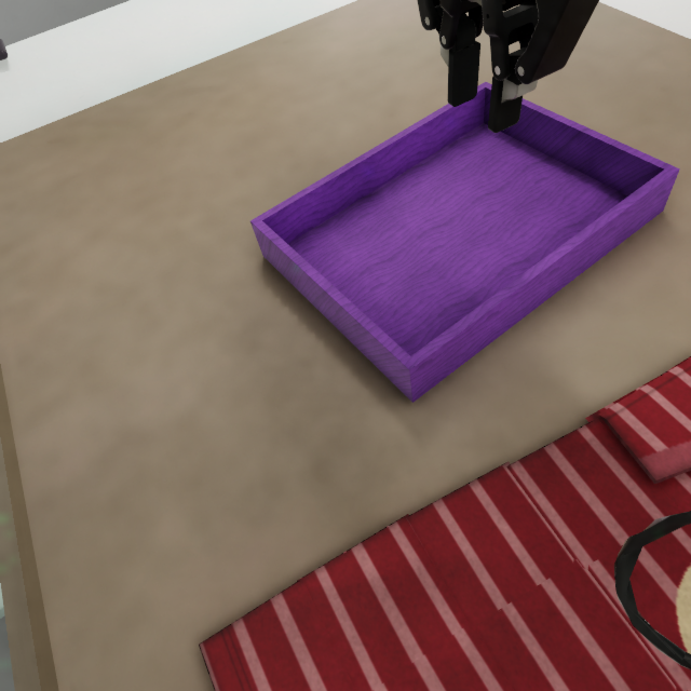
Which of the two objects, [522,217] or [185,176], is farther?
[185,176]

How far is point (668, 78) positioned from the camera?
58.6 centimetres

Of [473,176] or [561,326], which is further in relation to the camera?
[473,176]

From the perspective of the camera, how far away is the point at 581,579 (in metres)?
0.31

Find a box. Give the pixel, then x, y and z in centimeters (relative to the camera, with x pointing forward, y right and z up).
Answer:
[416, 296], at (45.4, 5.8, 4.0)

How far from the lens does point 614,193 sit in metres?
0.49

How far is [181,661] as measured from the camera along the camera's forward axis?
1.058 ft

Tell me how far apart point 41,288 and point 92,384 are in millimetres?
147

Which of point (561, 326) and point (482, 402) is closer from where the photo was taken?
point (482, 402)

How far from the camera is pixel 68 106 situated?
755 millimetres

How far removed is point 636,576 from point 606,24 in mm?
649

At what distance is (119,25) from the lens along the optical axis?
89.4cm

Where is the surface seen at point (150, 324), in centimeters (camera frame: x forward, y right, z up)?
(48.7, -17.2, 1.9)

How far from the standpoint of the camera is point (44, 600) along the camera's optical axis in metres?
0.36

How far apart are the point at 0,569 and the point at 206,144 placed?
0.47 meters

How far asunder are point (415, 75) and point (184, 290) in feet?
1.29

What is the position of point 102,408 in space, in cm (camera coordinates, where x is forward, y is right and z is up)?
(44.0, -19.4, -5.0)

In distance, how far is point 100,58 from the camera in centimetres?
82.9
